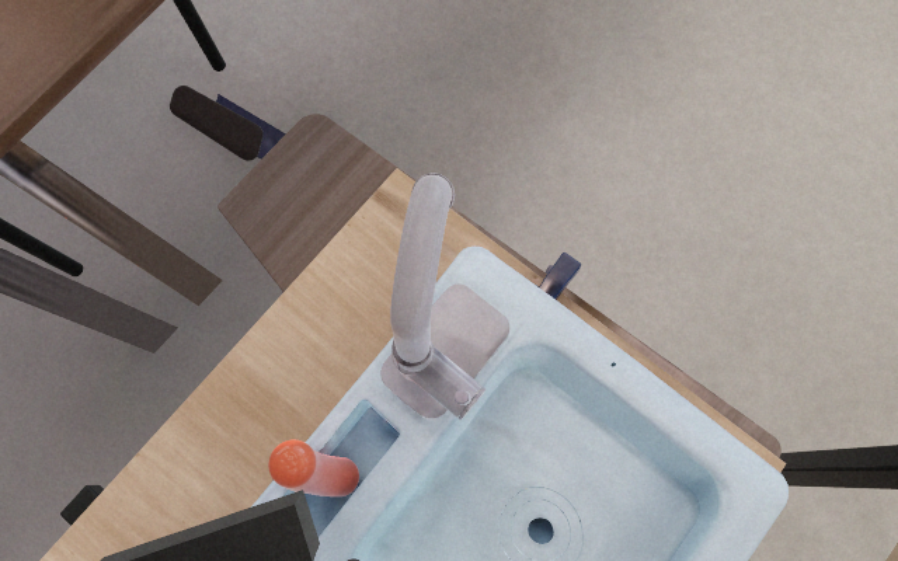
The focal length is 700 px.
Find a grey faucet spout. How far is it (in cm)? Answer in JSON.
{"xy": [417, 234], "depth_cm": 33.0}
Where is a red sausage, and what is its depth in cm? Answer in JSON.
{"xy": [295, 456], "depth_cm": 38.8}
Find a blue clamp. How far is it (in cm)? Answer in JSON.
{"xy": [549, 285], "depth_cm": 53.5}
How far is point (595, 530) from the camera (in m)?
0.50
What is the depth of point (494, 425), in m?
0.52
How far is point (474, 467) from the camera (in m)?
0.51
